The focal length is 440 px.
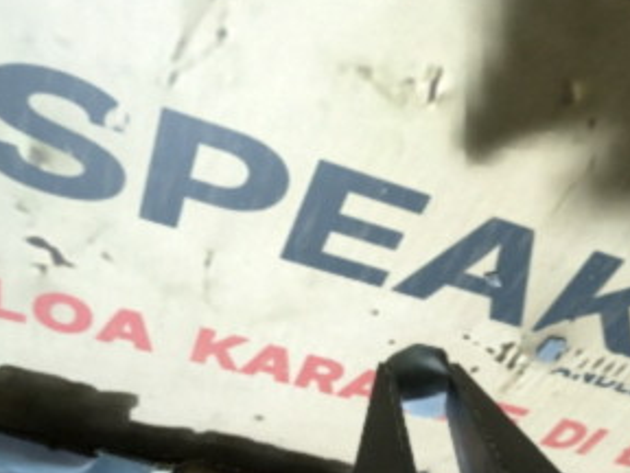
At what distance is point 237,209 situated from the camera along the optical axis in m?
0.165

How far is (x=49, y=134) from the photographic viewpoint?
15.0cm

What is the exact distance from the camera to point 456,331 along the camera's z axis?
200mm

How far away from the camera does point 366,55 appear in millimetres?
127

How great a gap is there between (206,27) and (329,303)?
0.118 m

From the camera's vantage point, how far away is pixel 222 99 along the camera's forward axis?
0.139 m

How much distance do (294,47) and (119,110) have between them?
0.062 meters

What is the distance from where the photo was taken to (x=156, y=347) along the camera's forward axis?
213mm

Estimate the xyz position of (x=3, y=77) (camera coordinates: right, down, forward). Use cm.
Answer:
(-9.8, -5.3, 13.8)

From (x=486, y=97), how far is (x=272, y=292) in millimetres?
113

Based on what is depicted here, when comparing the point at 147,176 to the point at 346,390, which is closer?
the point at 147,176

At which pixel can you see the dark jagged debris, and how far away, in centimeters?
(22,471), 22.7 centimeters

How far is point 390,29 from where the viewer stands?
0.398ft

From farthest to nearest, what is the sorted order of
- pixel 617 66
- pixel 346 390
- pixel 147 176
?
pixel 346 390, pixel 147 176, pixel 617 66

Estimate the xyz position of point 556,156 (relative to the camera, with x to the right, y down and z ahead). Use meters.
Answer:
(0.085, -0.030, 0.145)

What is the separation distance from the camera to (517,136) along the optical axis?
0.141m

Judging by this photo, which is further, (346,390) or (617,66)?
(346,390)

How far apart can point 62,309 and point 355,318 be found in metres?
0.122
